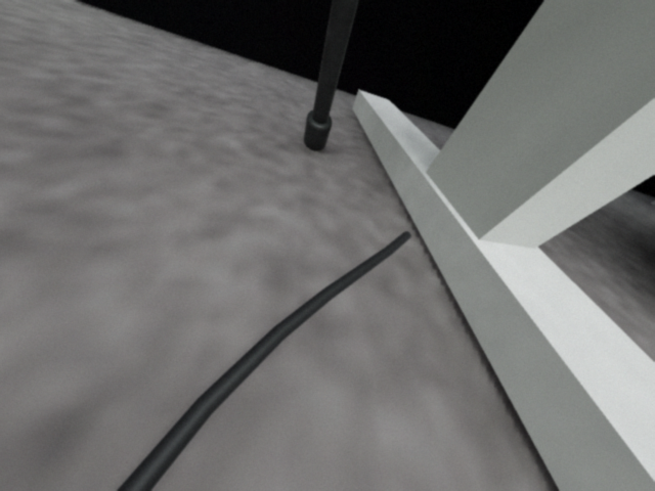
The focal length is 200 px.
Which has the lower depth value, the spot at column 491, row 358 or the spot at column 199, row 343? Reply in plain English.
The spot at column 199, row 343 sits closer.
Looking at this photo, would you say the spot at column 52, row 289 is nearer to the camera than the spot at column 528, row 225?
Yes
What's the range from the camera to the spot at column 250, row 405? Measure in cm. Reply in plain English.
I'd say 7.1 centimeters.
